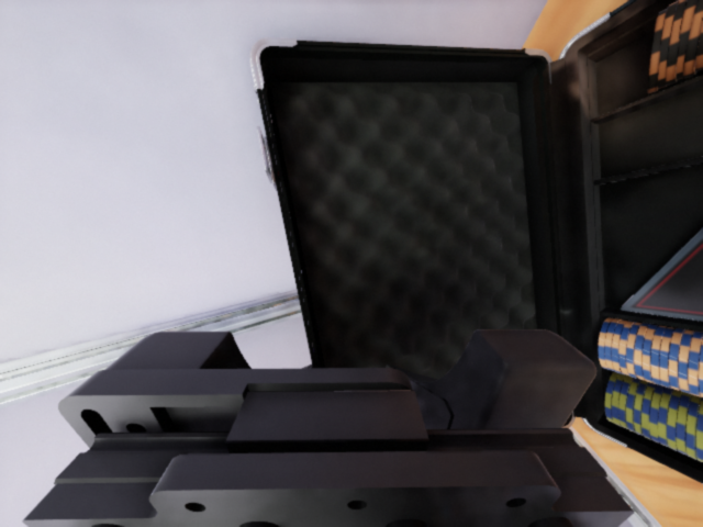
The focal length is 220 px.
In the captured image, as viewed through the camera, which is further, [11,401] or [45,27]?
[11,401]

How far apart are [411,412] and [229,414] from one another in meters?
0.033

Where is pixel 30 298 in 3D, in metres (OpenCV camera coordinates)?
(-0.255, 0.027, 0.172)

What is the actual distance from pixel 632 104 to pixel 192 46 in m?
0.269

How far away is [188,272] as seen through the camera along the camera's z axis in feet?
0.721

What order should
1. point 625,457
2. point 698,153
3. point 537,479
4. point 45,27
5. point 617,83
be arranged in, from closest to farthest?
point 537,479 → point 45,27 → point 698,153 → point 617,83 → point 625,457

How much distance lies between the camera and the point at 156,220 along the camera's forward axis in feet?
0.566

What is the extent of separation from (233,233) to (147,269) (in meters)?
0.081

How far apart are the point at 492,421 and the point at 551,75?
23.1cm

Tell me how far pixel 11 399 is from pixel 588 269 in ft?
1.632

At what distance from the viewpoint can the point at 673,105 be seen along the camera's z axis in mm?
136

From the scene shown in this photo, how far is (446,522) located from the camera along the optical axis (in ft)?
0.096

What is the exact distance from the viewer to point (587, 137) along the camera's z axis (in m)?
0.155

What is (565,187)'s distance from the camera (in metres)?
0.164

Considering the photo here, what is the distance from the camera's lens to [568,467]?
0.107 feet

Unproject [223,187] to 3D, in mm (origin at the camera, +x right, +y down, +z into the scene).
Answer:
(-104, -62, 177)

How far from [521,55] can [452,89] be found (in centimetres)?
4.8

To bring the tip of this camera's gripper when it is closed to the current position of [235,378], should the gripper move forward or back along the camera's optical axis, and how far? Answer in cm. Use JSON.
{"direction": "back", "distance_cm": 11.3}

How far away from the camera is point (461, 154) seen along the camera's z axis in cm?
16.6

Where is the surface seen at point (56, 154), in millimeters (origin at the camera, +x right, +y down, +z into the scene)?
(-170, -63, 125)

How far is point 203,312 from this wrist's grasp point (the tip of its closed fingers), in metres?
0.219

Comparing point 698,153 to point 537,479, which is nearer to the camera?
point 537,479

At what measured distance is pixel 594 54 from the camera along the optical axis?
14.9 centimetres

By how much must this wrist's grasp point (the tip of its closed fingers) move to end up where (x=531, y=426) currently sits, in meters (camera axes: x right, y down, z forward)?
(0.043, -0.036, -0.100)

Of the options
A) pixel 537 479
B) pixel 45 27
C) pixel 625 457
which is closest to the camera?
pixel 537 479

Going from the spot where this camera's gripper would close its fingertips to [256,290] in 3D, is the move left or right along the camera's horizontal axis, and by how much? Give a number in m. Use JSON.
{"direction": "left", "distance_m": 0.124}
